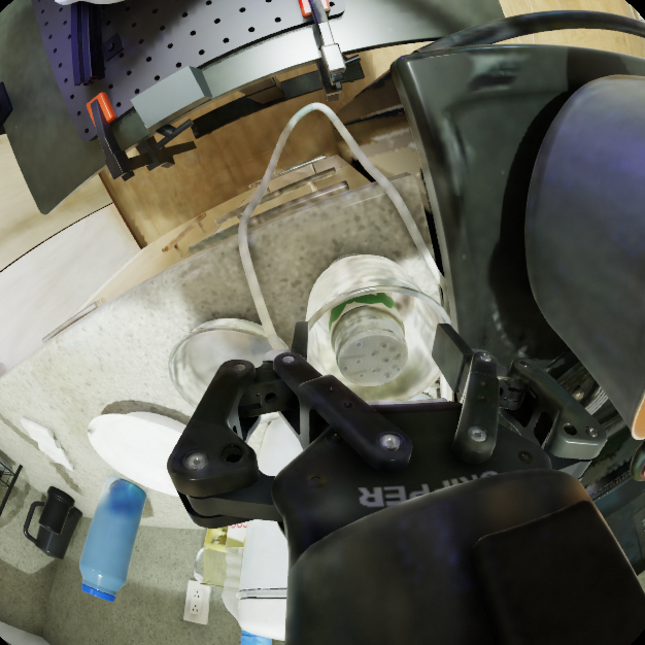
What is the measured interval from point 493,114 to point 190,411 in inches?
16.53

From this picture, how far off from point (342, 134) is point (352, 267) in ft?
0.410

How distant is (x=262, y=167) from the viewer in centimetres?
99.3

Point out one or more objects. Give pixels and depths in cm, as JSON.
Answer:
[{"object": "blue water bottle", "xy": [119, 511], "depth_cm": 42.5}, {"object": "paper towel", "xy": [46, 435], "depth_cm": 38.7}]

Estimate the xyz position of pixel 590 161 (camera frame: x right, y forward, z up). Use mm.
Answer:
(129, 93, 78)

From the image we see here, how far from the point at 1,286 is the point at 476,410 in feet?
2.827

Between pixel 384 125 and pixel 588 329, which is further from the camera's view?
pixel 384 125

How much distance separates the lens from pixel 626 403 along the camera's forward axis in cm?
9.6

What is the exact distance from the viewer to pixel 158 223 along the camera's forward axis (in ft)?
3.548

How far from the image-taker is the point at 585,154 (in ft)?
0.313

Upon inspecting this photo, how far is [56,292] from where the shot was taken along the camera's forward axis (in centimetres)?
59.5

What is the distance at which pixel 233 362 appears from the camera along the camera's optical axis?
116mm

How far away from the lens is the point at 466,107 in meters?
0.143

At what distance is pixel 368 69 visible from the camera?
794 mm

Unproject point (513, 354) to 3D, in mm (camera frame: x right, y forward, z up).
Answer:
(188, 261, -32)

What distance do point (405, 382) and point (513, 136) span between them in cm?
19.8

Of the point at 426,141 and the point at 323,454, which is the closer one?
the point at 323,454

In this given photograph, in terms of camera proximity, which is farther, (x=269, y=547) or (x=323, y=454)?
(x=269, y=547)
